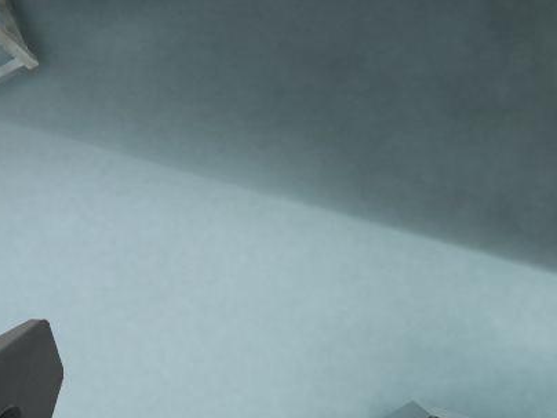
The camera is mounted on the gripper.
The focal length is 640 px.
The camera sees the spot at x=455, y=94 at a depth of nine hundred ninety-seven millimetres.
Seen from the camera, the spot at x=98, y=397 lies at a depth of nine hundred fifty-five millimetres.
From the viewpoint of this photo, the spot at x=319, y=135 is one thousand six millimetres away.
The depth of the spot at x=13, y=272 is one thousand eleven millimetres.
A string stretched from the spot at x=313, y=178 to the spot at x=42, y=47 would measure five hundred eight millimetres.
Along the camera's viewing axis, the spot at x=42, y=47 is one thousand ninety millimetres out.
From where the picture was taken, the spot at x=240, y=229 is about nine hundred eighty-seven millimetres away.
